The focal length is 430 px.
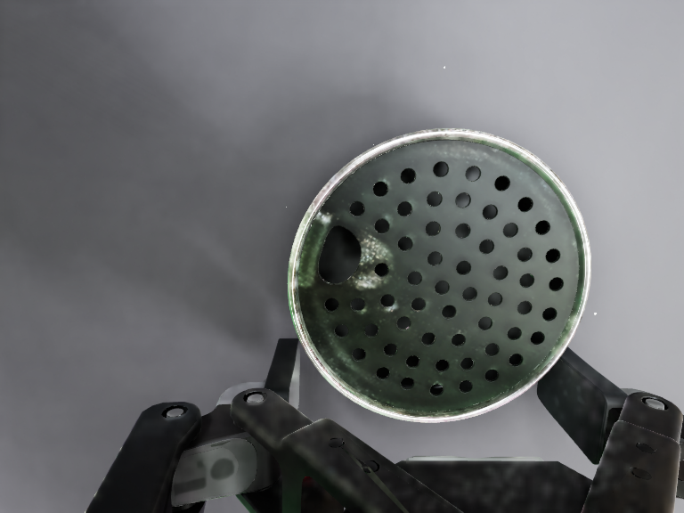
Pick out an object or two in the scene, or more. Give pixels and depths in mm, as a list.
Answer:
- round drip tray (438, 133): 116 mm

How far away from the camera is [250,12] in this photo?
141mm

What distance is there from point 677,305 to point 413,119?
12.8 centimetres

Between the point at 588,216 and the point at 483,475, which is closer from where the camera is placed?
the point at 483,475

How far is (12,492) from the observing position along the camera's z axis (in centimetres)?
17.9

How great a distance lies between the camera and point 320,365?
13.0 cm

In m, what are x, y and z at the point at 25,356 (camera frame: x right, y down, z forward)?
(-0.123, 0.039, 0.166)

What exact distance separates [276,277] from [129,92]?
81mm

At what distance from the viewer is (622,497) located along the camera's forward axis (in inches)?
2.80

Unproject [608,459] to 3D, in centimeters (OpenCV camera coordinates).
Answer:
(5.0, 3.8, 8.0)

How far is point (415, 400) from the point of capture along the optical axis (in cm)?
13.7

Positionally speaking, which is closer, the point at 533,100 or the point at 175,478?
the point at 175,478

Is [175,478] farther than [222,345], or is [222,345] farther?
[222,345]

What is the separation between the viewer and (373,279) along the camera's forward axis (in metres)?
0.13

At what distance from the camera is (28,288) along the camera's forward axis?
160 millimetres

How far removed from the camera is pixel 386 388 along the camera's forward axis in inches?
5.33

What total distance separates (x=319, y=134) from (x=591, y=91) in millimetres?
97

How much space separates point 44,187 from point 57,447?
106 mm
